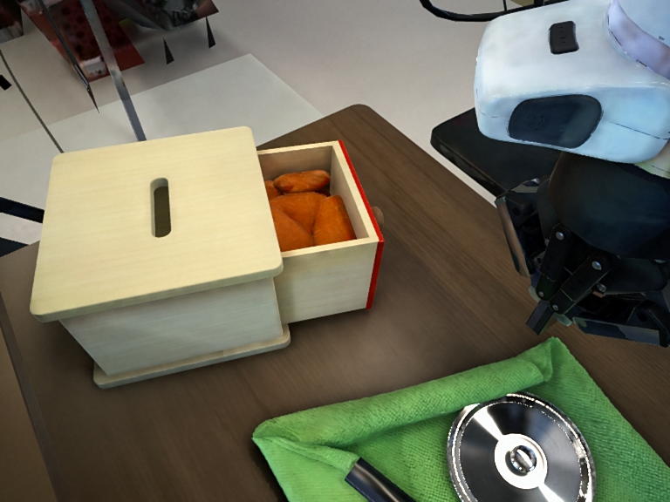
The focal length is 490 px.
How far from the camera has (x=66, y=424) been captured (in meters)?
0.354

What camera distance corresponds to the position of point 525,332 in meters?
0.399

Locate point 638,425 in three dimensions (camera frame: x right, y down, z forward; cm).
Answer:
(22.0, 12.7, 35.2)

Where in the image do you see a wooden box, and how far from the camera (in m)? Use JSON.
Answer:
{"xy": [153, 295], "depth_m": 0.295}

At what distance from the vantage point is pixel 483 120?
0.194m

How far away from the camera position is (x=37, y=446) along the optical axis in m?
0.220

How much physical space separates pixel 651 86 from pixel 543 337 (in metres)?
0.272

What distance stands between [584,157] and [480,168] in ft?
0.997

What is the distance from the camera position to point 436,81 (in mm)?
1896

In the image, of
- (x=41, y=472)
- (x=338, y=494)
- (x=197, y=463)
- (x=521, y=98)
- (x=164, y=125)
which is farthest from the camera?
(x=164, y=125)

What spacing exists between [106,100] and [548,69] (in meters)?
1.950

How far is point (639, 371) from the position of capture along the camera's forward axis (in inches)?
14.87

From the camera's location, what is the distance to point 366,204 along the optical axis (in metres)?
0.362

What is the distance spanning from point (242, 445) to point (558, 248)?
248mm

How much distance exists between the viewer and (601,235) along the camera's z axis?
22.7cm

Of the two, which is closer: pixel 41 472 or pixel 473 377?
pixel 41 472

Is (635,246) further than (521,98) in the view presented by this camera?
Yes

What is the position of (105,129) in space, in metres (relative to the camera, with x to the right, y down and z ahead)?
(-0.808, -0.429, 1.712)
